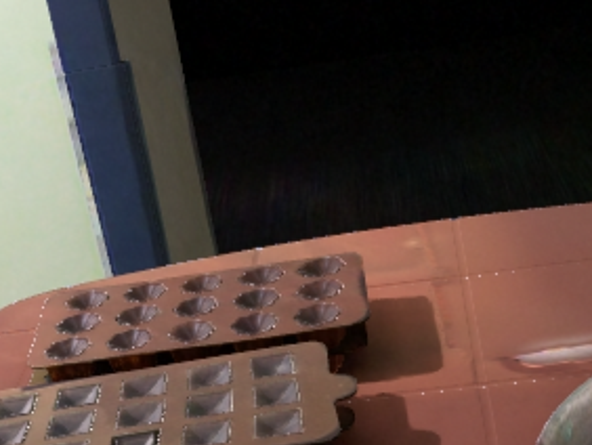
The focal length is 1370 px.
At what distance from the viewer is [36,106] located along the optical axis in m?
1.806

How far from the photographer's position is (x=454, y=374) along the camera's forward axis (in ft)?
2.647

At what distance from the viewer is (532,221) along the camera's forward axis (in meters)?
1.010

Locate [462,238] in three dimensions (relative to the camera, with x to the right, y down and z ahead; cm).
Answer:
(12.3, 1.2, 100.1)

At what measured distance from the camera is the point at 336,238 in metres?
1.040

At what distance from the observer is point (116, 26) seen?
1.844 meters

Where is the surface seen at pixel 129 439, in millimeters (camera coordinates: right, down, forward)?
(-88, 115, 723)

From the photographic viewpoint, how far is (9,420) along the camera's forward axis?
2.506 feet

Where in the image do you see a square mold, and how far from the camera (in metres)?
(57, 431), 0.749 metres

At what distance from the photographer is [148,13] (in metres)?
1.950

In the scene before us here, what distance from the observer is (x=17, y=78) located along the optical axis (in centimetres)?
179.4
